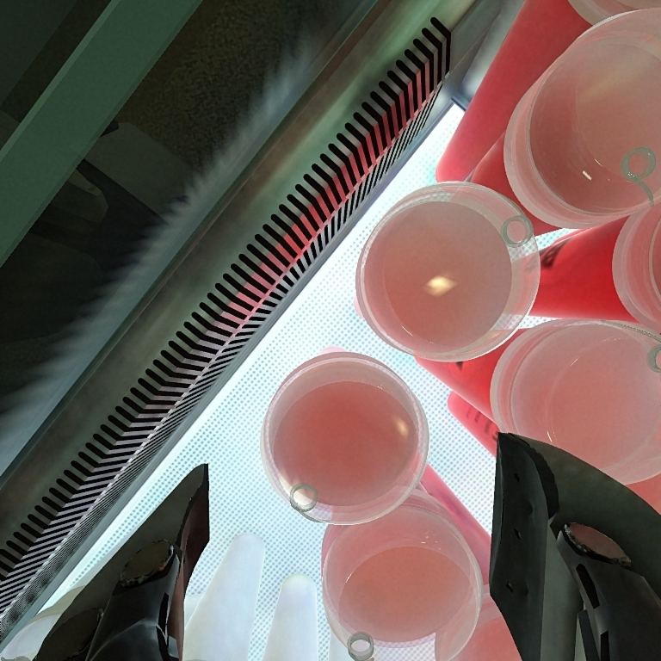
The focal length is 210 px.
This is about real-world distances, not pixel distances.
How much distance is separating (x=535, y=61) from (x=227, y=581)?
1.840 ft

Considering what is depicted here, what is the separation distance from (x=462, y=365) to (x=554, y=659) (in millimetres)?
145

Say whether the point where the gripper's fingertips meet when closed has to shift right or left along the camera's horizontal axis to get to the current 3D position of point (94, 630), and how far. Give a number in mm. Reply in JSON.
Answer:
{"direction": "left", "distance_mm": 49}

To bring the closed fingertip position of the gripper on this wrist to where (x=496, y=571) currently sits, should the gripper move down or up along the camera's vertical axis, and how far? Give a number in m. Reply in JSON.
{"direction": "down", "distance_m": 0.020}

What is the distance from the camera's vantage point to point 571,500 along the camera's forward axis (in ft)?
0.158

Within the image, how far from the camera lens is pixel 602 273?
0.434 ft

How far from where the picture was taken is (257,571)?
27.4 cm

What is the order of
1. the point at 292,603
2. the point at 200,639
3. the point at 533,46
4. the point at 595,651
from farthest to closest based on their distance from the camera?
the point at 292,603, the point at 200,639, the point at 533,46, the point at 595,651

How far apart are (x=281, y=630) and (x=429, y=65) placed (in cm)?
63.5

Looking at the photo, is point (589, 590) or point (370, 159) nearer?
point (589, 590)

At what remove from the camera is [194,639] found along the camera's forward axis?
199 mm

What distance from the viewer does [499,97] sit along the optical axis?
16.7cm

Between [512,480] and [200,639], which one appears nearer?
[512,480]

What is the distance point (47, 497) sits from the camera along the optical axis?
0.669 feet

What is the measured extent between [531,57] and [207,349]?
33.9 cm

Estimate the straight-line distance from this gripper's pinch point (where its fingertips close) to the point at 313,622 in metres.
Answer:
0.361

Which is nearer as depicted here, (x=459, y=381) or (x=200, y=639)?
(x=459, y=381)

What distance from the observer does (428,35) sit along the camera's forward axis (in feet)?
0.609

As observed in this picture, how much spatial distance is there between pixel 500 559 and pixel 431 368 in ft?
0.587

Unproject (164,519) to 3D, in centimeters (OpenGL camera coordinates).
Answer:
(-4.7, -5.4, -5.9)

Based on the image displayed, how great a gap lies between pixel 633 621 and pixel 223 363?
305 millimetres

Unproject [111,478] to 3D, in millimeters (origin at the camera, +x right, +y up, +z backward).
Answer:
(-238, -161, -224)

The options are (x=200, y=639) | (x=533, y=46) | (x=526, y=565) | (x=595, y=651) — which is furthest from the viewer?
(x=200, y=639)

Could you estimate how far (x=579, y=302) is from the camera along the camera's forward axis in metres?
0.152

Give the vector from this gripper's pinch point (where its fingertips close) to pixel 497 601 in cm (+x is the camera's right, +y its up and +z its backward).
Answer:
(5.0, -2.8, 3.0)

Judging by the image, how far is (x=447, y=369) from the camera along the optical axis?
0.193m

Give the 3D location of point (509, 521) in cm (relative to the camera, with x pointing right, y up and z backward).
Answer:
(5.9, -6.3, -6.7)
